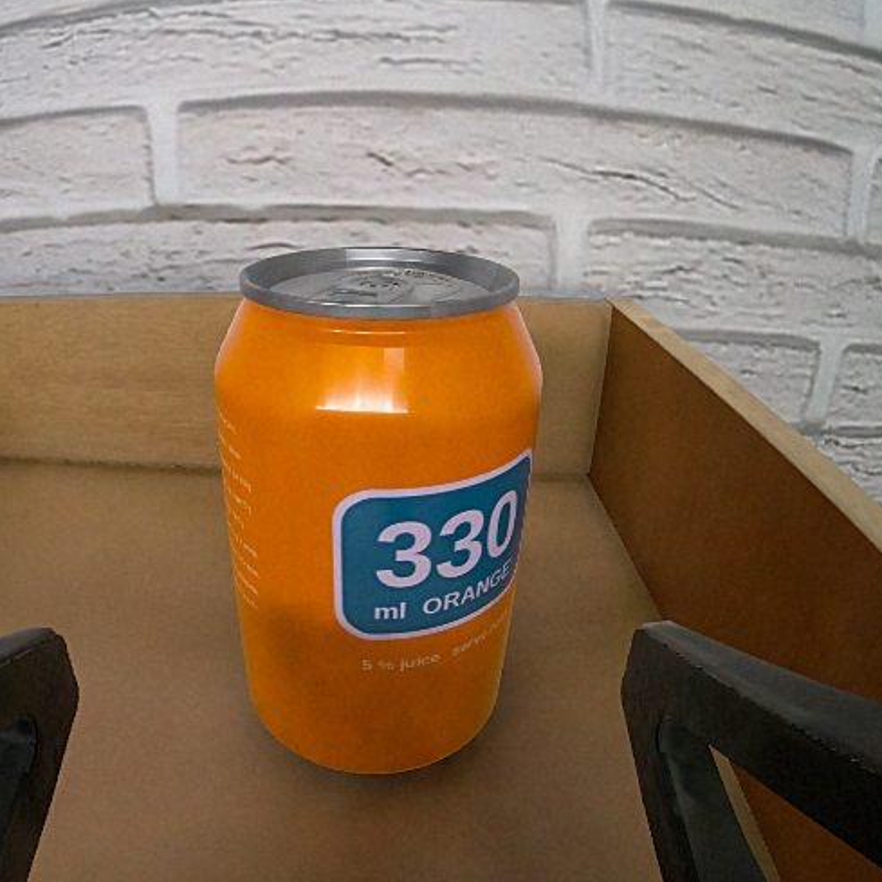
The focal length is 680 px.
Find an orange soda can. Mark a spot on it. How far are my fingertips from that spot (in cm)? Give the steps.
Where the fingertips would meet: at (343, 681), depth ≈ 8.3 cm
Orange soda can: at (376, 345), depth ≈ 10.7 cm
Ahead = object depth − fingertip depth = 10.7 − 8.3 = 2.4 cm
Right of the fingertips ≈ 0.4 cm
Down from the fingertips ≈ -4.5 cm
Total distance = √(ahead² + right² + down²) = √(2.4² + 0.4² + (-4.5)²) = 5.1 cm
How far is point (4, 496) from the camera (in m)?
0.263
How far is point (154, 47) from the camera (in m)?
0.247
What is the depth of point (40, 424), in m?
0.287
